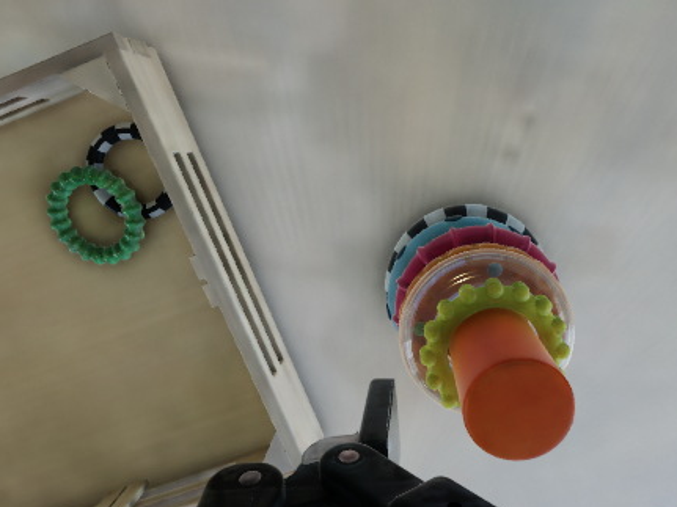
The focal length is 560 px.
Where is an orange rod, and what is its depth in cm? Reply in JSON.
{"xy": [505, 421], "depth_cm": 19.5}
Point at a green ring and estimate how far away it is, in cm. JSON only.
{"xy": [107, 181], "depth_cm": 34.7}
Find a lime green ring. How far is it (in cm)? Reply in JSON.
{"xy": [456, 314], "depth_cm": 24.8}
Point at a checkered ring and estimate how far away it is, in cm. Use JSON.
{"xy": [128, 129], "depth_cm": 34.8}
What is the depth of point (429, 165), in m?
0.364
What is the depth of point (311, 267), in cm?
38.2
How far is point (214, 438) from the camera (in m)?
0.409
